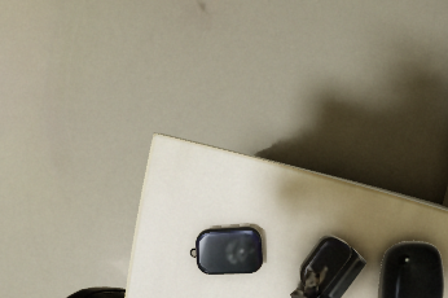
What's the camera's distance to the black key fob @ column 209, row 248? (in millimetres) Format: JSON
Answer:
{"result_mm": 299}
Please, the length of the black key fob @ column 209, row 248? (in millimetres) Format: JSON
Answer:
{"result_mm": 60}
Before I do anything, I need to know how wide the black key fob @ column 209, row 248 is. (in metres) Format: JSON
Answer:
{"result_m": 0.040}
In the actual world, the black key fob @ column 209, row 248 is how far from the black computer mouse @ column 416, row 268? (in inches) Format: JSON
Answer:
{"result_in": 6.8}
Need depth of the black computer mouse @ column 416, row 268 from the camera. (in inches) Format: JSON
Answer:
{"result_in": 11.1}
